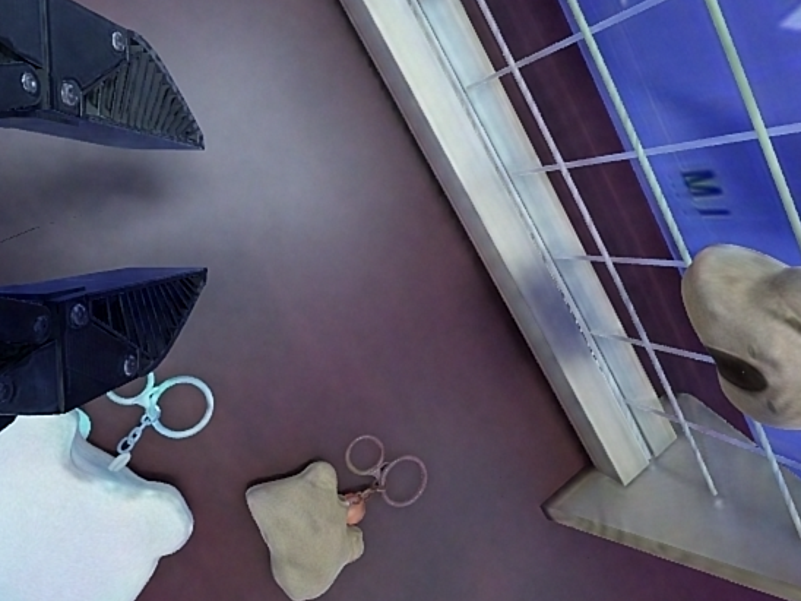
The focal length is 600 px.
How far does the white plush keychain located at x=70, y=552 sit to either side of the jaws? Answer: Left by 6.7 centimeters
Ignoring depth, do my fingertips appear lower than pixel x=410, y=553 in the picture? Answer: No
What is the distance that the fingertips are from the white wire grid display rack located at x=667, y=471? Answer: 31.0 centimeters
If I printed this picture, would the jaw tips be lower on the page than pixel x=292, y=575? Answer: No
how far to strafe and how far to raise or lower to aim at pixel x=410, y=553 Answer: Right by 6.2 centimeters, down by 19.7 centimeters
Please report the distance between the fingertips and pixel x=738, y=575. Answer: 29.7 centimeters
